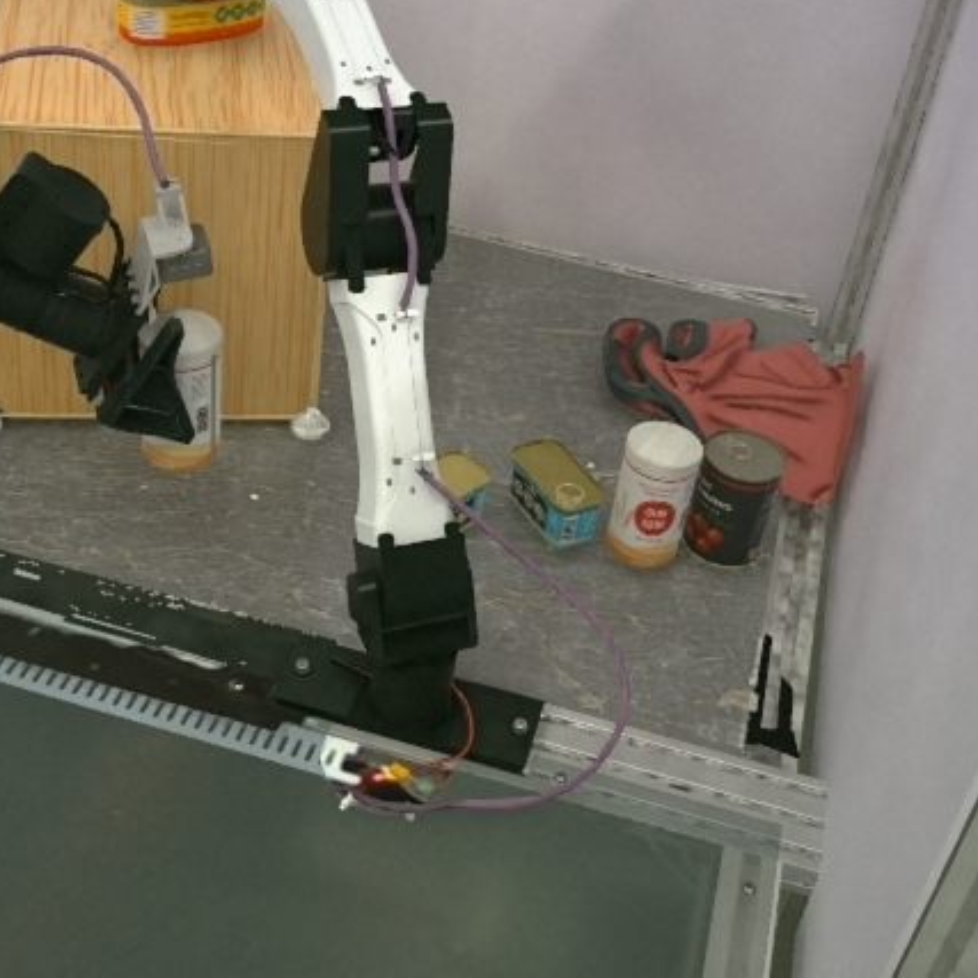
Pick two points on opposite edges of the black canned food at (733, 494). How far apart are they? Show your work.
Real size ≈ 12.6 cm
Opposite edges: (711, 565), (753, 431)
Apparent size = √((753 − 711)² + (565 − 431)²) = 140 px
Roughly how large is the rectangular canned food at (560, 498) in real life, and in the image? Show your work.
Real size ≈ 10.8 cm
Opposite edges: (514, 446), (592, 534)
Apparent size = √((592 − 514)² + (534 − 446)²) = 118 px
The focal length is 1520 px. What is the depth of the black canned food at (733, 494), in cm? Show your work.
Distance from the camera = focal length × real size / apparent size = 1520 × 12.6 / 140 = 136.8 cm
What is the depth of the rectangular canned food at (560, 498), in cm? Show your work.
Distance from the camera = focal length × real size / apparent size = 1520 × 10.8 / 118 = 139.1 cm
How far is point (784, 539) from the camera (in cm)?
146.2
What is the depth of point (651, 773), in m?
1.159
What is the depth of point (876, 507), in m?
1.270
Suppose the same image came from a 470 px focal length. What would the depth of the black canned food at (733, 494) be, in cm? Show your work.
Distance from the camera = focal length × real size / apparent size = 470 × 12.6 / 140 = 42.3 cm
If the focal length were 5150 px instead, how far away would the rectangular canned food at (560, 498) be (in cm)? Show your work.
Distance from the camera = focal length × real size / apparent size = 5150 × 10.8 / 118 = 471.4 cm
